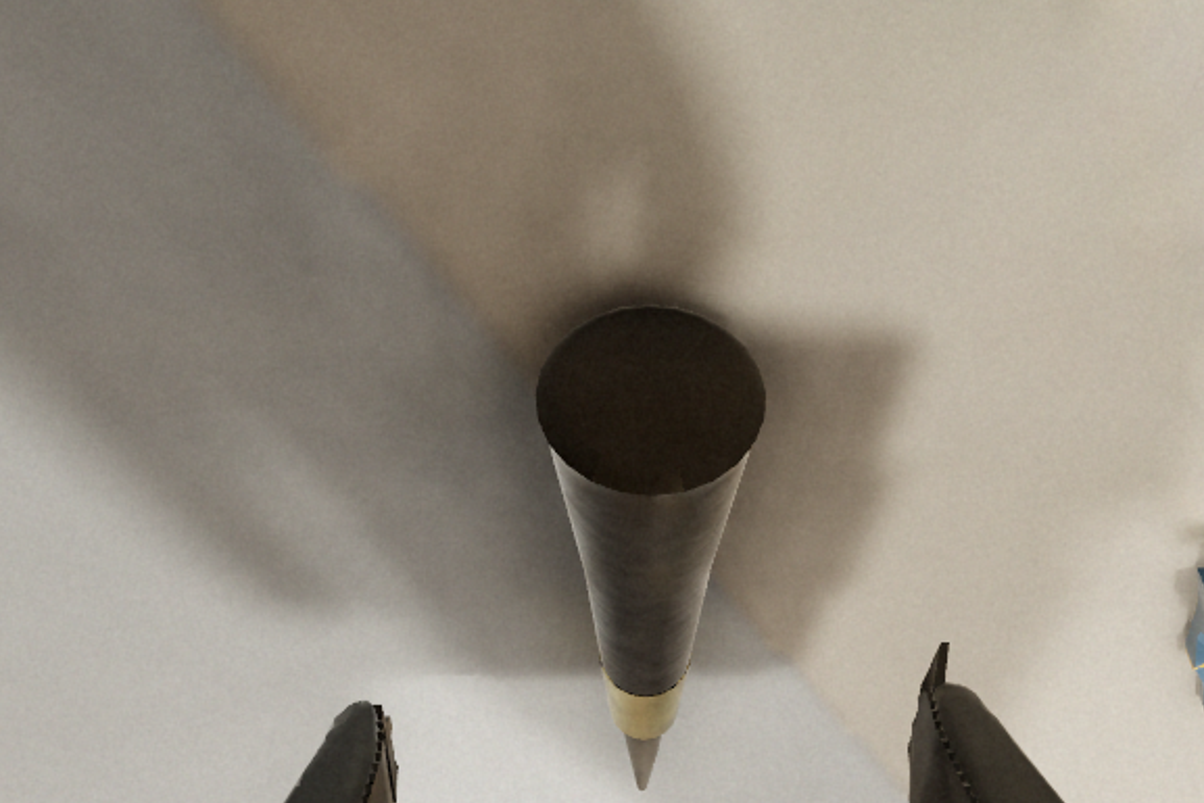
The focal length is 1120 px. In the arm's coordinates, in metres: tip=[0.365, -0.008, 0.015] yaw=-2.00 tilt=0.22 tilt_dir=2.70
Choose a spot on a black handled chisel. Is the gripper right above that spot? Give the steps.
Black handled chisel: at (649, 407)
Spot straight below the gripper: (654, 617)
Gap right in the picture ≈ -0.001 m
Gap up in the picture ≈ 0.030 m
Picture right, in the arm's axes = (cos(yaw), sin(yaw)) = (cos(-2.00), sin(-2.00)) = (-0.416, -0.909)
Picture up, in the arm's axes = (-sin(yaw), cos(yaw)) = (0.909, -0.416)
Move = gap right × picture right + gap up × picture up = -0.001 × (-0.416, -0.909) + 0.030 × (0.909, -0.416) = (0.028, -0.012) m
New position = tip + move = (0.365, -0.008) + (0.028, -0.012) = (0.393, -0.020) m
Distance to move = √(0.028² + (-0.012)²) = 0.030 m
Lined up (within 0.02 m)? 0.030 ≥ 0.02, so no
